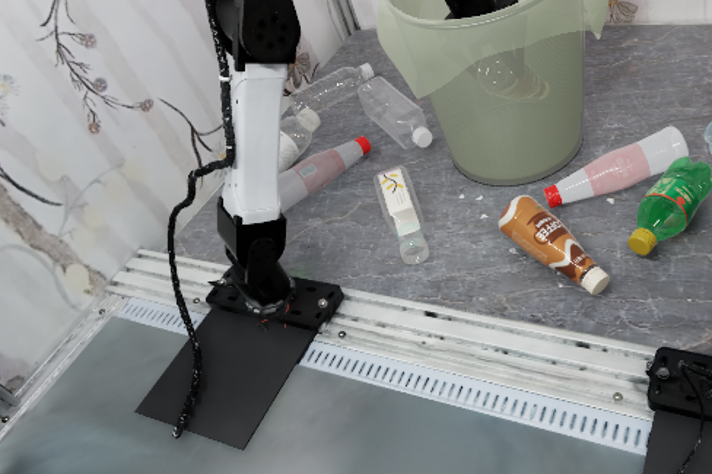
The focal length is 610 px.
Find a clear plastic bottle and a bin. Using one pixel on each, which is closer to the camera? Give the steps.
Clear plastic bottle: at (371, 94), depth ≈ 107.5 cm
Bin: at (488, 118), depth ≈ 82.5 cm
Comparison: 82.5 < 107.5
Answer: bin
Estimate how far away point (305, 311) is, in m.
0.817
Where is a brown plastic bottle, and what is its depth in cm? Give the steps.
Location: (544, 241)
Edge pixels: (506, 206), (586, 272)
Size in pixels = √((586 - 506)² + (272 - 206)²) = 104 px
Actual size ≈ 13.8 cm
Depth = focal length × actual size / size in pixels = 610 × 13.8 / 104 = 80.9 cm
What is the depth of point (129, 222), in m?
1.002
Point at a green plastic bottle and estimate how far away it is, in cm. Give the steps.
Location: (685, 184)
Edge pixels: (654, 185), (695, 212)
Size in pixels = √((695 - 654)² + (212 - 185)²) = 49 px
Actual size ≈ 6.0 cm
Depth = focal length × actual size / size in pixels = 610 × 6.0 / 49 = 74.7 cm
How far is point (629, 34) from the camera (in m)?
1.138
